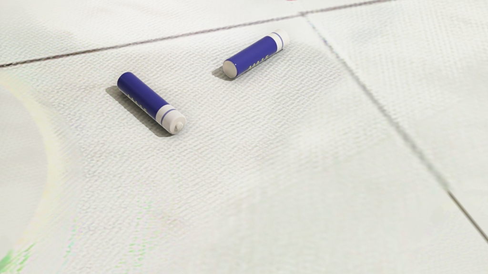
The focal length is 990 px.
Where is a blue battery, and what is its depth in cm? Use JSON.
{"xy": [156, 105], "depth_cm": 47.1}
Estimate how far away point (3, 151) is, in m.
0.45
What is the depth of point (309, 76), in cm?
51.6
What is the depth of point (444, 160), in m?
0.47
